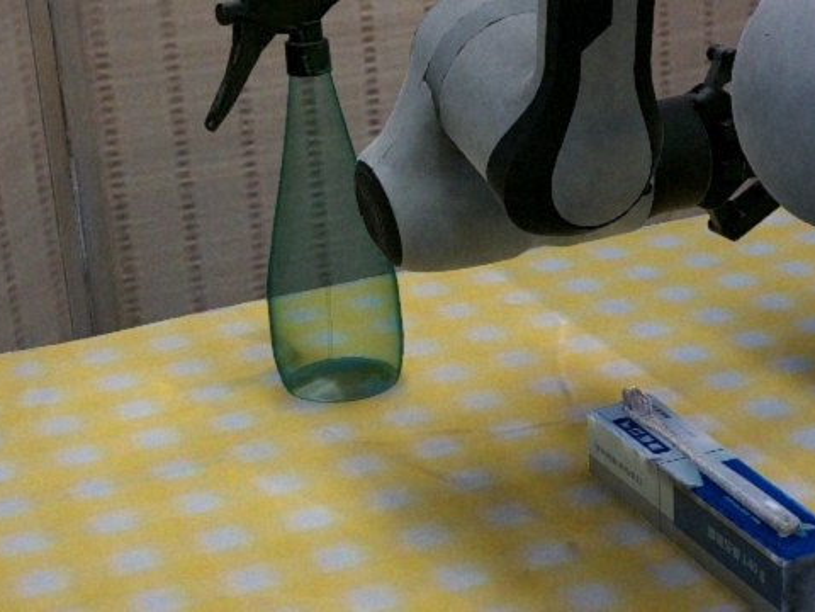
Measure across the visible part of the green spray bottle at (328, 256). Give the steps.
Actual size: about 23.1 cm
Opposite edges: (311, 76), (343, 402)
Size in pixels = sqrt((343 - 311)^2 + (402 - 76)^2) = 328 px
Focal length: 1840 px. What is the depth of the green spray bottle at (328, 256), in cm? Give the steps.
Depth = focal length * actual size / size in pixels = 1840 * 23.1 / 328 = 129.6 cm
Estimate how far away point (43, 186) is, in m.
1.707
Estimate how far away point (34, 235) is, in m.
1.701
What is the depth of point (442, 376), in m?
1.346
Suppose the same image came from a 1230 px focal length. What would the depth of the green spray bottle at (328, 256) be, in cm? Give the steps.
Depth = focal length * actual size / size in pixels = 1230 * 23.1 / 328 = 86.6 cm
